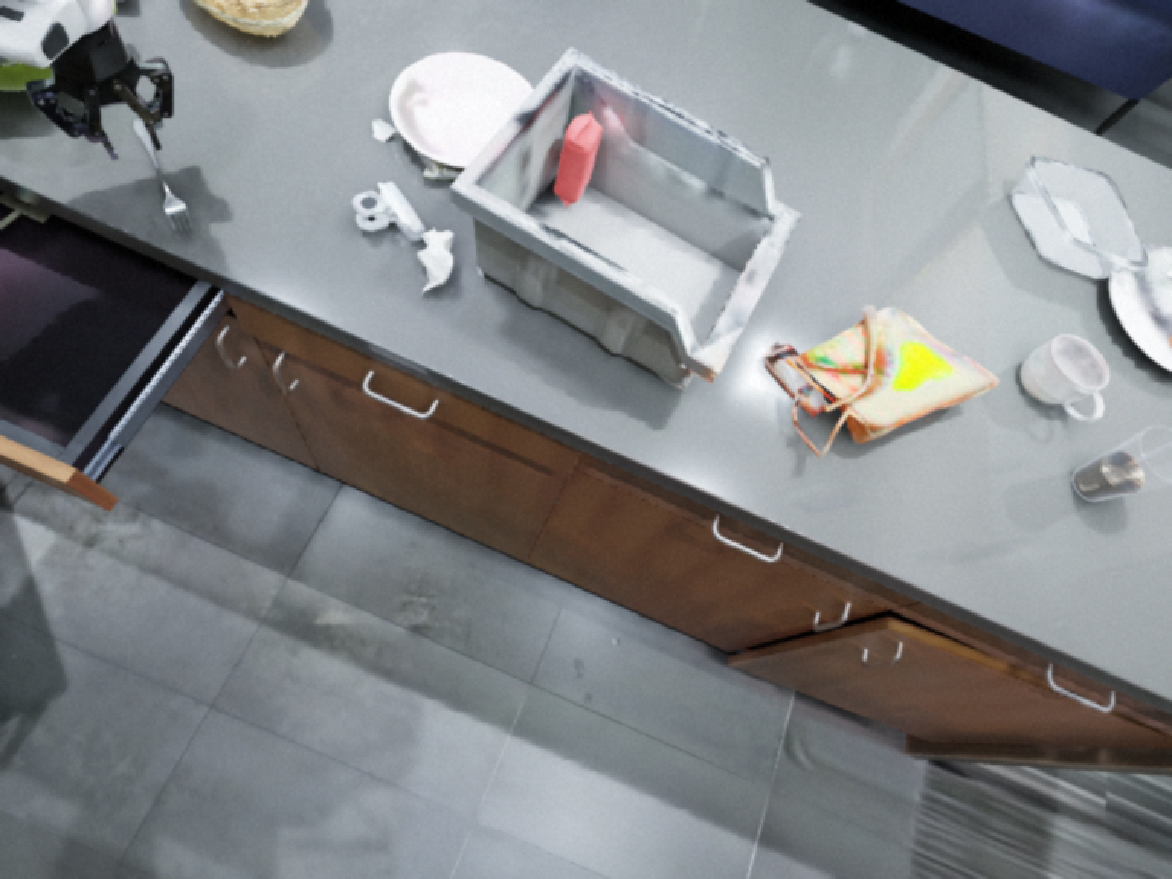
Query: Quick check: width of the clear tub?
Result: The real width of the clear tub is roughly 155 mm.
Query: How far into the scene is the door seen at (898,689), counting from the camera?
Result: The estimated depth of the door seen at (898,689) from the camera is 1320 mm.
